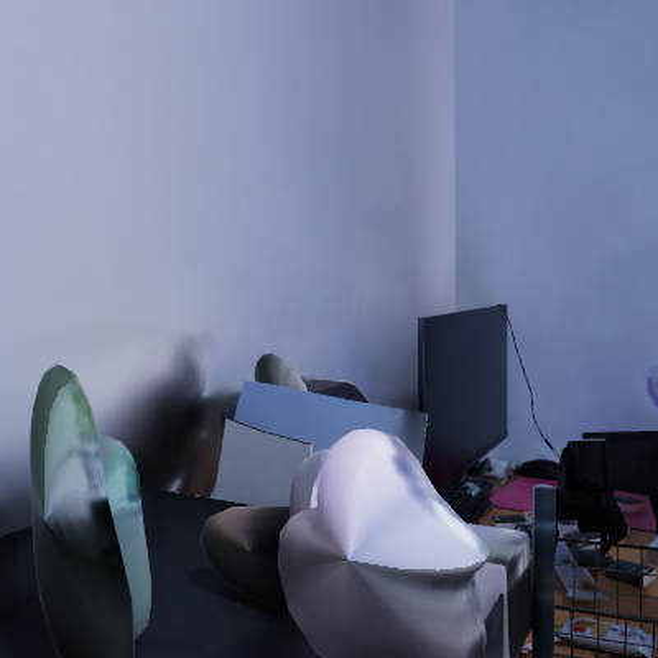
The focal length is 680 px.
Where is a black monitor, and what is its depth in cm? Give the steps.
Position in the image: (464, 349)
Edges: (461, 311), (463, 473)
Apparent size = sqrt((463 - 461)^2 + (473 - 311)^2) = 162 px
True size: about 32.9 cm
Depth = focal length * true size / apparent size = 680 * 32.9 / 162 = 138.1 cm
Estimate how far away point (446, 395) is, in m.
1.29
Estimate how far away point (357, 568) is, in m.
0.40
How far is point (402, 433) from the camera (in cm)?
77.6
